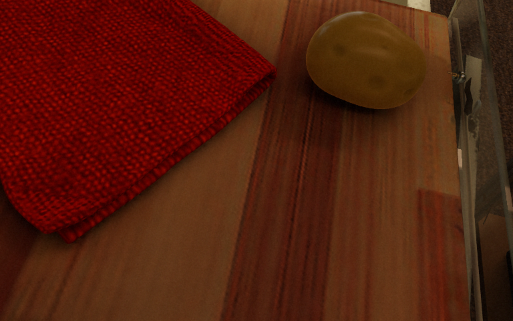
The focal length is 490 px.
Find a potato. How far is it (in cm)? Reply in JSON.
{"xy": [371, 43], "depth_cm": 16.9}
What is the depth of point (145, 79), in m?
0.177
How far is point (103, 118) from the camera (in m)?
0.166
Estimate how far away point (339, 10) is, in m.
0.226
